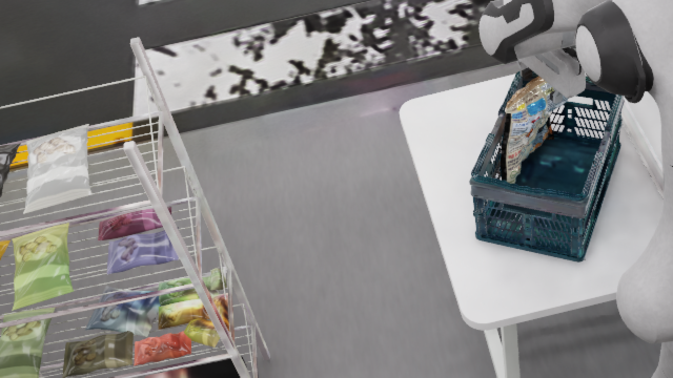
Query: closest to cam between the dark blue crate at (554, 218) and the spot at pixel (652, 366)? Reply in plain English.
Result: The dark blue crate at (554, 218) is the nearer one.
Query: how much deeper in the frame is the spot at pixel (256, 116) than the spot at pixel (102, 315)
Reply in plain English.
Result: Estimated 1.07m.
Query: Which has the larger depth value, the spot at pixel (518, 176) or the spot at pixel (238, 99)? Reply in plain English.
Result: The spot at pixel (238, 99) is more distant.
